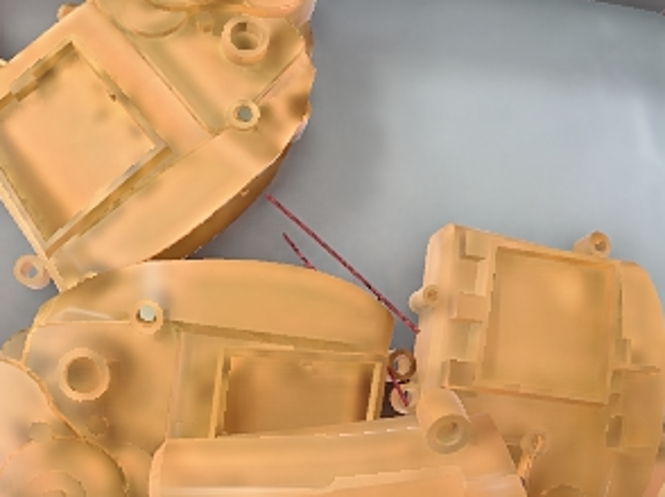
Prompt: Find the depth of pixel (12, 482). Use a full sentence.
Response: The camera sees pixel (12, 482) at a depth of 12.7 centimetres.

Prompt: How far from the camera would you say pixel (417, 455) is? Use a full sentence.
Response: In this image, the depth of pixel (417, 455) is roughly 11.1 centimetres.

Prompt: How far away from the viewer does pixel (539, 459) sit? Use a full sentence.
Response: The depth of pixel (539, 459) is 16.4 centimetres.

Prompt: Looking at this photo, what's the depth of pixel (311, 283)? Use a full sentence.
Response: The distance from the camera to pixel (311, 283) comes out to 15.7 centimetres.

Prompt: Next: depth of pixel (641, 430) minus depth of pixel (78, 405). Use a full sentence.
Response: The offset in depth of pixel (641, 430) relative to pixel (78, 405) is 2.9 centimetres.

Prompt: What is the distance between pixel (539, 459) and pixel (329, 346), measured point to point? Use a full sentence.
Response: A straight line from pixel (539, 459) to pixel (329, 346) would be 6.1 centimetres long.

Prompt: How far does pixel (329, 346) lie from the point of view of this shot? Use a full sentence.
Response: The picture puts pixel (329, 346) at a depth of 15.8 centimetres.

